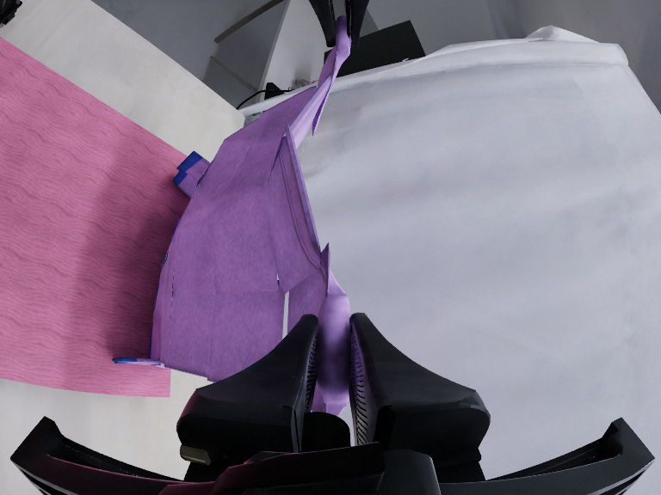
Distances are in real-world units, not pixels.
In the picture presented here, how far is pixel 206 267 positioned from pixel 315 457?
0.839 feet

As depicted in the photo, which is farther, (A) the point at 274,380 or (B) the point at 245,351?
(B) the point at 245,351

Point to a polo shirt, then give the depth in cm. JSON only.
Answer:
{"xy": [210, 301], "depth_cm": 24.1}

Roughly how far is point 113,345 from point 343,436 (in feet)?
1.378

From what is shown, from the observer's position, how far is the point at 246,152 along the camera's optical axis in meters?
0.300

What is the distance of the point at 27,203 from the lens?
246mm

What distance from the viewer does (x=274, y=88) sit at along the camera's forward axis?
961mm

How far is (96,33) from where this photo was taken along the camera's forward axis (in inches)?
15.35

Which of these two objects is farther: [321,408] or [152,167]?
[152,167]

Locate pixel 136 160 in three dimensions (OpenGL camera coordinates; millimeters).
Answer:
(-315, 142, -408)

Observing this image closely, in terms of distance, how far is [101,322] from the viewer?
1.068 feet

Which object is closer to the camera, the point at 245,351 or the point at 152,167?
the point at 245,351

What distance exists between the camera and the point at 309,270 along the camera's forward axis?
0.159 meters

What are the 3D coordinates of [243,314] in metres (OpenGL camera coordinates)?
(-0.065, -0.049, -0.214)

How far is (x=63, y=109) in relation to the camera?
287 millimetres

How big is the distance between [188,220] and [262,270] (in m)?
0.141

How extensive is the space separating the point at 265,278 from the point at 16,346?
346mm

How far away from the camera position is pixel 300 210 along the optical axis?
15.3 cm
